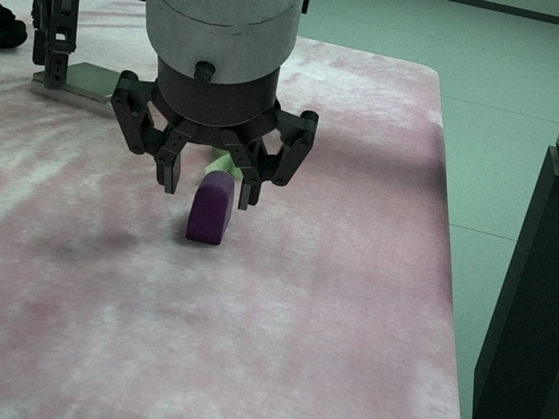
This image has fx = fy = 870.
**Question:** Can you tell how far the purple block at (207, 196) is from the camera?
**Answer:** About 25.8 in

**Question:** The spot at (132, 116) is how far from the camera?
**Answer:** About 22.7 in

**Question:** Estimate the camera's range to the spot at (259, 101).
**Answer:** About 20.6 in

